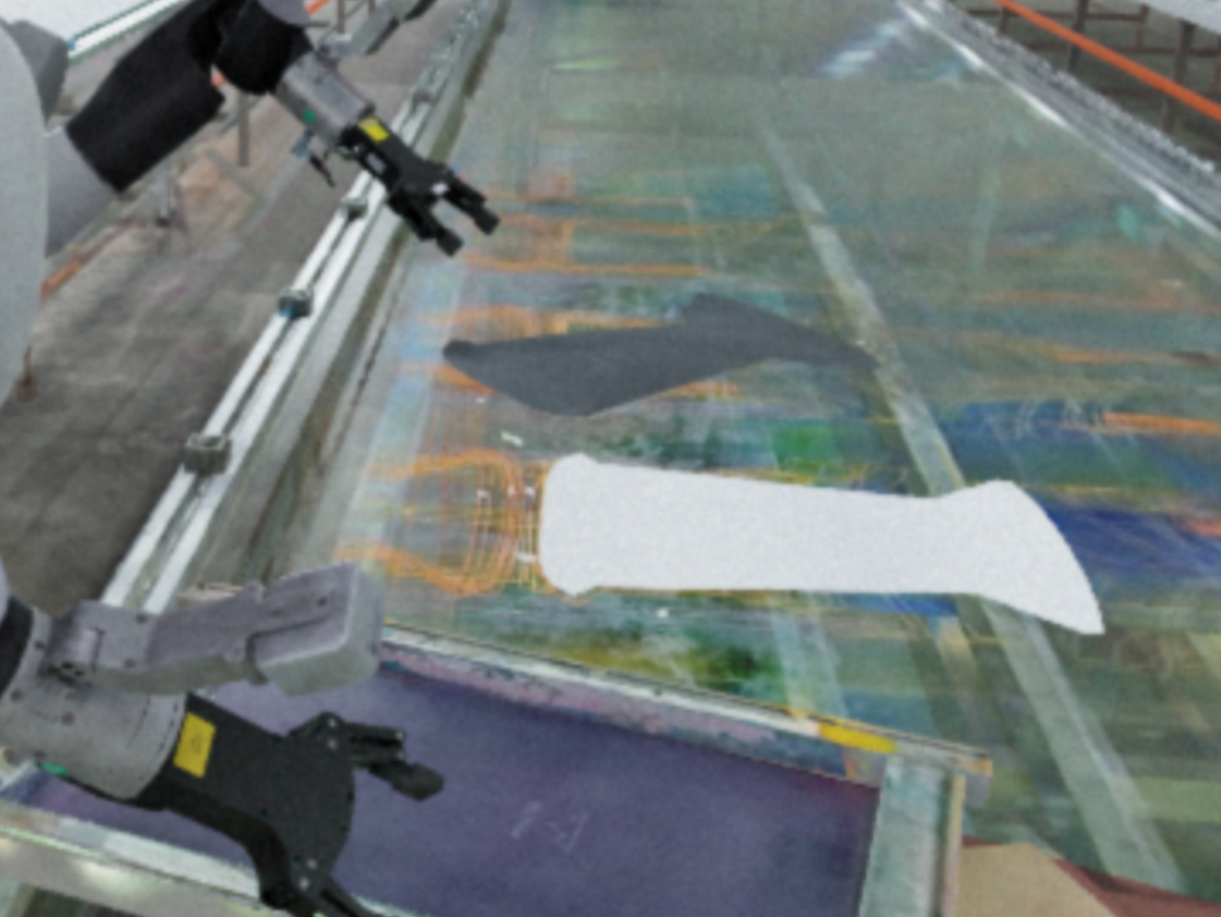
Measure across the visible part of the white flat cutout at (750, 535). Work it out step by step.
Real span: about 46.8 cm
Edge pixels: (543, 520), (1077, 559)
Apparent span = sqrt((1077 - 543)^2 + (559 - 520)^2) = 535 px
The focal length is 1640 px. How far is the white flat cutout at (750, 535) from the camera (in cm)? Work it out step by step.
Depth = focal length * real span / apparent span = 1640 * 46.8 / 535 = 143.5 cm
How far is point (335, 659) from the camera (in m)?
0.593
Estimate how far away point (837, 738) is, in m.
1.082
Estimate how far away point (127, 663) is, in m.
0.632
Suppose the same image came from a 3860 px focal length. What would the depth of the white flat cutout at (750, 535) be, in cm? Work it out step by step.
Depth = focal length * real span / apparent span = 3860 * 46.8 / 535 = 337.7 cm
